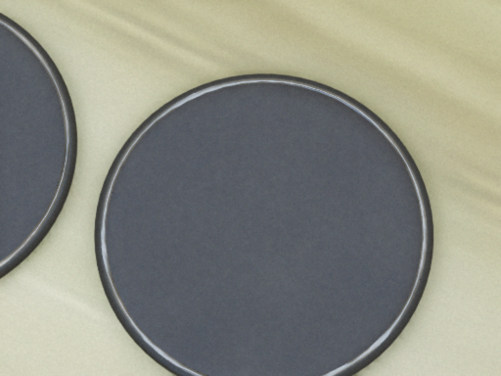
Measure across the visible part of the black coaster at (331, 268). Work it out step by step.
True size ≈ 11.1 cm
Edge pixels: (95, 224), (433, 224)
Apparent size = 433 - 95 = 338 px
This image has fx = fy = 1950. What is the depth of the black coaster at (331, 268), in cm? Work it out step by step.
Depth = focal length · true size / apparent size = 1950 · 11.1 / 338 = 64.0 cm
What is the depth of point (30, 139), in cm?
64.7
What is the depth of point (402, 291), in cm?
63.1
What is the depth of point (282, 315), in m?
0.63
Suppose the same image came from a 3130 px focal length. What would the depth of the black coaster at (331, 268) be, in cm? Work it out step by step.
Depth = focal length · true size / apparent size = 3130 · 11.1 / 338 = 102.8 cm
